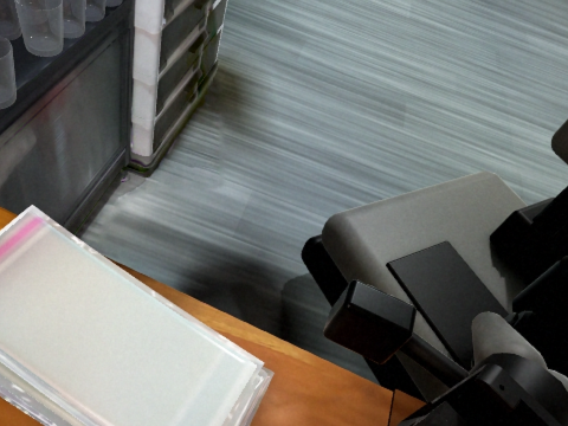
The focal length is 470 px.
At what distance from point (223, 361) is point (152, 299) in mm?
65

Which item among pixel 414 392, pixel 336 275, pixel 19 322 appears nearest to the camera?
pixel 19 322

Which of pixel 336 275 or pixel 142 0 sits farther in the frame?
pixel 336 275

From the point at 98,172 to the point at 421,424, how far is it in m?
0.76

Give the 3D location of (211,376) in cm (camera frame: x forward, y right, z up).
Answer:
(30.1, -4.6, -10.4)

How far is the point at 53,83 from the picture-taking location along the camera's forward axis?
0.60m

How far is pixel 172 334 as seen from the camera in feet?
1.03

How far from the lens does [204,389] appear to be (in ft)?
0.96

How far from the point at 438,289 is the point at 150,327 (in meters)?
0.58

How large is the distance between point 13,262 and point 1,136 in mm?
285

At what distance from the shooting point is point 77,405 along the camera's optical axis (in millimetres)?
271

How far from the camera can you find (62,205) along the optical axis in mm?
746

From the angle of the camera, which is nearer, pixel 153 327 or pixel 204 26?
pixel 153 327

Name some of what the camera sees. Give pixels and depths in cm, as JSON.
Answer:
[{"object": "plastic packet", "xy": [148, 360], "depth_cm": 29.8}]

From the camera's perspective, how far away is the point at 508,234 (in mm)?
863

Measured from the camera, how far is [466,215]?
929mm

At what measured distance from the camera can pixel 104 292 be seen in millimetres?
319

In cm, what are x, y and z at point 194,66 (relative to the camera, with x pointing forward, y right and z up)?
(107.1, -20.3, 33.2)
